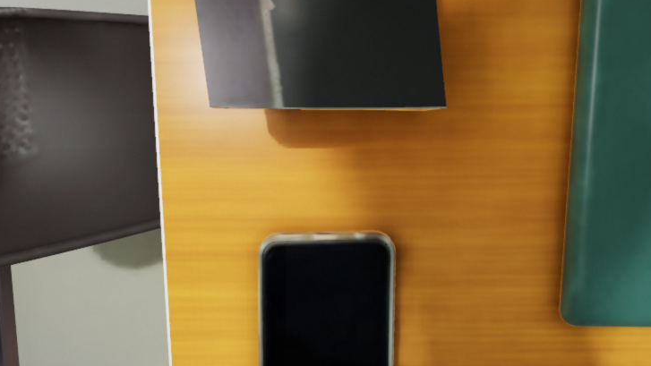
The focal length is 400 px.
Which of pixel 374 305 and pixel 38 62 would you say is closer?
pixel 374 305

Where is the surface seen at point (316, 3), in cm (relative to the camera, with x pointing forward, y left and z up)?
(16.1, 0.3, 7.1)

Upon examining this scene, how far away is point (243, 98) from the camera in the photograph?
161mm

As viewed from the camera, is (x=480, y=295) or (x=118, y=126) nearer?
(x=480, y=295)

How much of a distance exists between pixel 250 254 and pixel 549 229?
0.585 feet

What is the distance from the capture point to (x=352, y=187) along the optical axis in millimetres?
234

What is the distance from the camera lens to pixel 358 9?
0.161m

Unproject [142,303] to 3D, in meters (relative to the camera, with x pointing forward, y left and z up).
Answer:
(1.045, 0.476, -0.317)

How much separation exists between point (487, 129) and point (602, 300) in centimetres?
11.5

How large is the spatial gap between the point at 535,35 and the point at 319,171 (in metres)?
0.144

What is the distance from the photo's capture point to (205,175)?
236 millimetres

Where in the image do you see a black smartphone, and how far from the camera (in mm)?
[311,356], 227 mm

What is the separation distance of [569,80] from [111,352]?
1.202 meters

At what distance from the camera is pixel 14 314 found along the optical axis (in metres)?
1.056

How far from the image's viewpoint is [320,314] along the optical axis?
0.226m

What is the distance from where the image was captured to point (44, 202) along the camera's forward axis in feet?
2.061

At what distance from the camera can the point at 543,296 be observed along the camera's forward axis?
0.776ft
